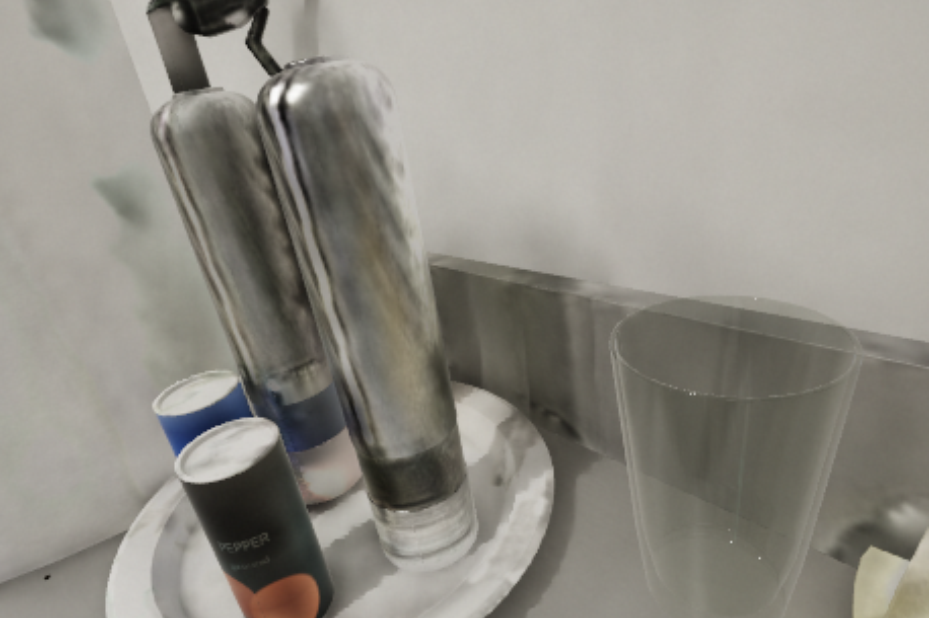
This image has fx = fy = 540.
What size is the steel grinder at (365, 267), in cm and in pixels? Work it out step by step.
True size ≈ 21.4 cm
Endpoints: (313, 57), (441, 567)
Apparent size = √((441 − 313)² + (567 − 57)²) = 526 px
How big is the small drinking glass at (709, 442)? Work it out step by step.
True size ≈ 12.6 cm
Endpoints: (661, 607), (752, 295)
Apparent size = √((752 − 661)² + (607 − 295)²) = 325 px
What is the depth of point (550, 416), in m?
0.330
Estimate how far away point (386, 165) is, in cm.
18.4
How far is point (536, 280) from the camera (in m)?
0.303
